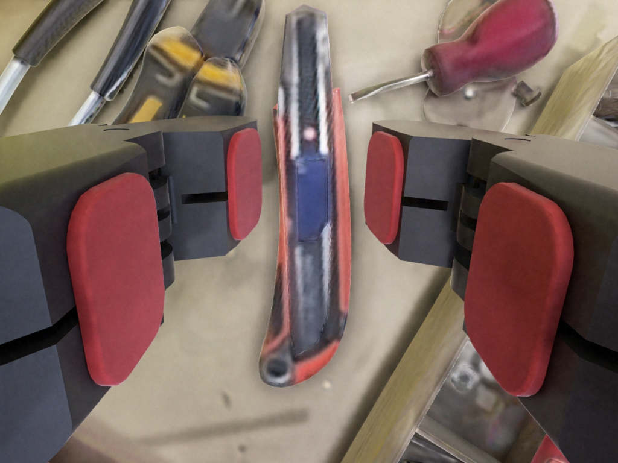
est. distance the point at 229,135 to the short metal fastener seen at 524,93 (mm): 140
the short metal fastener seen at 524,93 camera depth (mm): 192
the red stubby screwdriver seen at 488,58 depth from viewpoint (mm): 177
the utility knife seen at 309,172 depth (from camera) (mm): 178
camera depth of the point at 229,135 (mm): 126
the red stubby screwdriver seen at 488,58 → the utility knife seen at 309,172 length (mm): 87
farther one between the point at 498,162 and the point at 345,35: point at 345,35
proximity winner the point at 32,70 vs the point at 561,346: point at 561,346
